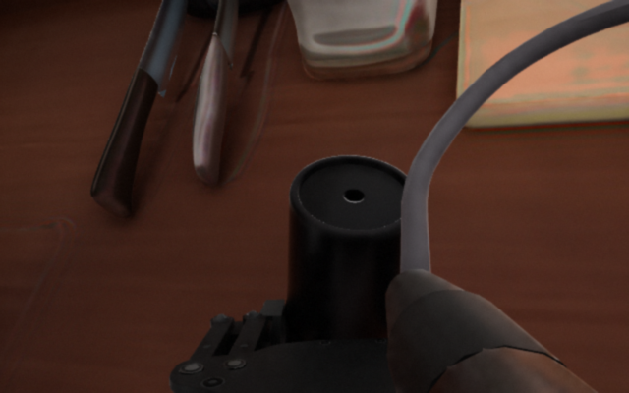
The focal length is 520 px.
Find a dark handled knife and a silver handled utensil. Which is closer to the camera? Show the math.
Dark handled knife: pixel (145, 84), depth: about 42.1 cm
Silver handled utensil: pixel (204, 121), depth: about 37.9 cm
Depths: 37.9 < 42.1
Closer: silver handled utensil
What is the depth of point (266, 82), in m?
0.445
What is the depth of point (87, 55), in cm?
55.2
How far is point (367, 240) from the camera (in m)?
0.144
